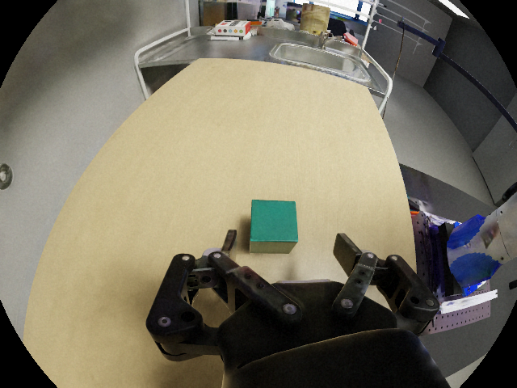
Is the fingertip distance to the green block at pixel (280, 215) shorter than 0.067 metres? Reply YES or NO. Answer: YES.
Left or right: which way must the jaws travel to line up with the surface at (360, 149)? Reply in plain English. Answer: With the gripper as reference, the surface at (360, 149) sits to the right.
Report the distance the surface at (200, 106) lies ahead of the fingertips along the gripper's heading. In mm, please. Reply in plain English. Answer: Counting only the direction the gripper points, the surface at (200, 106) is ahead of the jaw tips by 283 millimetres.
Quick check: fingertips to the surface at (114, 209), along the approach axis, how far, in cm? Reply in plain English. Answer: The remaining forward travel before the fingers are even with the surface at (114, 209) is 8.0 centimetres.
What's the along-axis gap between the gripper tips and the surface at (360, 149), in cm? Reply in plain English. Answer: Moving straight along its axis, the tool tip reaches the level of the surface at (360, 149) after 20.7 centimetres.
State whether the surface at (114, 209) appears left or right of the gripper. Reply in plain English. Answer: To line up with the surface at (114, 209), the gripper must shift left.
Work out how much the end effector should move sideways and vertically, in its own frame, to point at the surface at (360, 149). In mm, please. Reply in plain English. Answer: To center the surface at (360, 149) on the tool axis, the gripper moves 184 millimetres right and 77 millimetres up.
